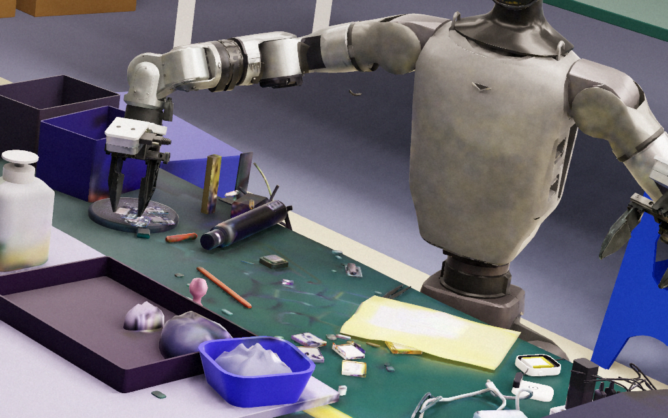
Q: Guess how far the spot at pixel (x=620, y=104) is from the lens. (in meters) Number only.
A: 2.31
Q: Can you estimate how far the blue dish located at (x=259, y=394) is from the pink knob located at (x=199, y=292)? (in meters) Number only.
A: 0.25
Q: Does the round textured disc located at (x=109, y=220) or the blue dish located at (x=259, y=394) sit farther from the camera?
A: round textured disc
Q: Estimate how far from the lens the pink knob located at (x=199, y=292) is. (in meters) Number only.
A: 2.20
